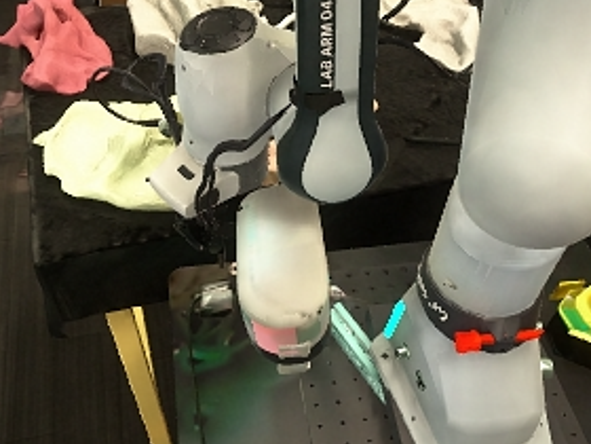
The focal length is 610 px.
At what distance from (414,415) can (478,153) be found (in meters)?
0.348

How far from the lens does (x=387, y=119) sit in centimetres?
101.0

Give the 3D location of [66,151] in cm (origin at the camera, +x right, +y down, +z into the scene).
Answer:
(-33.3, -10.2, 89.7)

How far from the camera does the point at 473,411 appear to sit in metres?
0.571

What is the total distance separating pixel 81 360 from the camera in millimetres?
1656

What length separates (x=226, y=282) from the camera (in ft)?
2.681

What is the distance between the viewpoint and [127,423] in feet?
5.056

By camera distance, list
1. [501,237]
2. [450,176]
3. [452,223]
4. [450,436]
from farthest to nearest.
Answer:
[450,176] → [450,436] → [452,223] → [501,237]

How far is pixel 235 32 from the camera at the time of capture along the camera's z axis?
0.536m

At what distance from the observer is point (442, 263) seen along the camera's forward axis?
1.841 ft

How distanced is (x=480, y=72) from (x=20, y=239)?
1.828m

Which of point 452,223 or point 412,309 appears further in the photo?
point 412,309

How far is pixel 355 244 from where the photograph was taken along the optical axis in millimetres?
961

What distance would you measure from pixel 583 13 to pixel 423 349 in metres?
0.356

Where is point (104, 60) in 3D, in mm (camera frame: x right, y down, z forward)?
(-323, -272, 1054)

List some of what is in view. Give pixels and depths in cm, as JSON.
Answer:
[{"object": "pink cloth", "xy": [58, 49], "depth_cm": 100.4}]

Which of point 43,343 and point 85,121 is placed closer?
point 85,121

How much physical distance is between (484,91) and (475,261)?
6.93 inches
